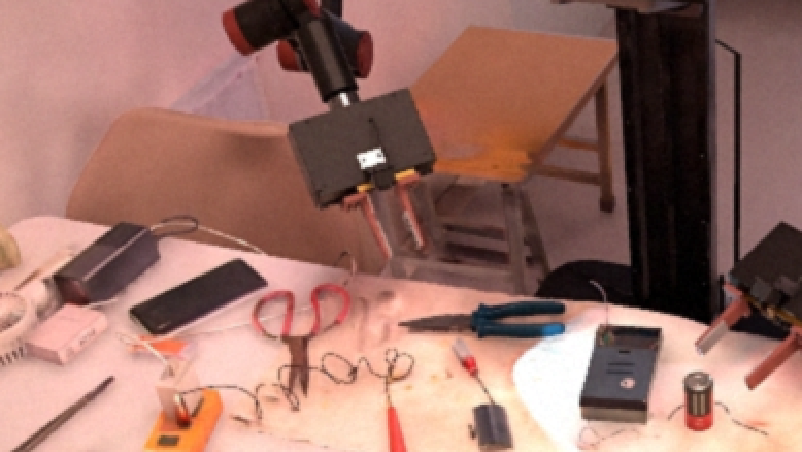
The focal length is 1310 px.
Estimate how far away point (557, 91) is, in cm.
266.4
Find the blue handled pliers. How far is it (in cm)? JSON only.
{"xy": [450, 320], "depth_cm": 154.2}
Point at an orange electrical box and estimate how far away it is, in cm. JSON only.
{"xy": [159, 446], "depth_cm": 140.1}
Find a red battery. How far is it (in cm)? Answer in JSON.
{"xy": [695, 389], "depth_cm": 135.7}
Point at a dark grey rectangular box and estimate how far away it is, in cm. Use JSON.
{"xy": [629, 360], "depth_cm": 143.6}
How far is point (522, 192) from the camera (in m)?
2.55
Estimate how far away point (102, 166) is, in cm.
186.6
